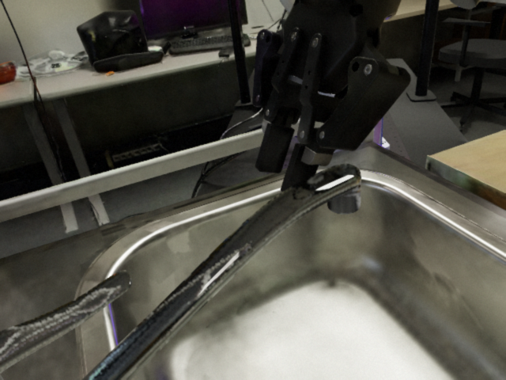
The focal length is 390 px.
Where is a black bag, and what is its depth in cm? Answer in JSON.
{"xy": [138, 55], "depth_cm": 198.1}
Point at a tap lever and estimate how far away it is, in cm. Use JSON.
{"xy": [69, 317], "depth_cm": 21.6}
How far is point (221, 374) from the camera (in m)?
0.46
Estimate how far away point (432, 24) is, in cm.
107.0
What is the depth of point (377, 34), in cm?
23.0
